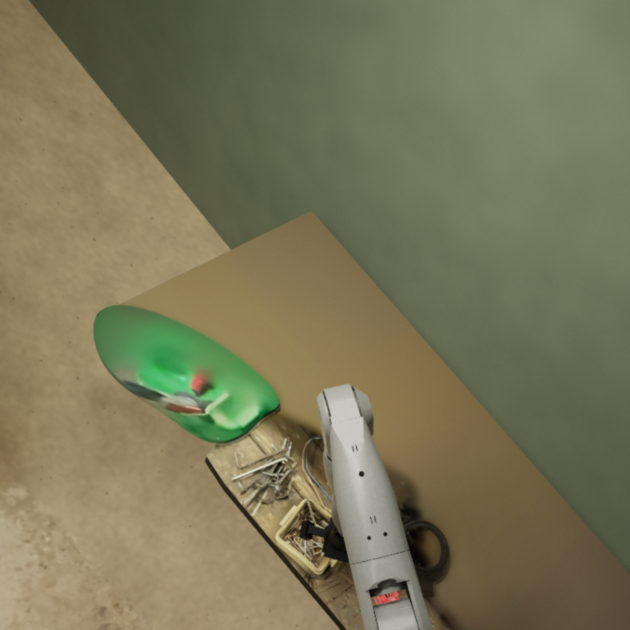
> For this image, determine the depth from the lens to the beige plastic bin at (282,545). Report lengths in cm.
201
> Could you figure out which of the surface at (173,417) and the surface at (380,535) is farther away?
surface at (173,417)
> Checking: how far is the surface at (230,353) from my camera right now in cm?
225
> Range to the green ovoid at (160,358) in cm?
215
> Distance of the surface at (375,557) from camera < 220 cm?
yep
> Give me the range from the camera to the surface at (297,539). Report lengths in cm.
204
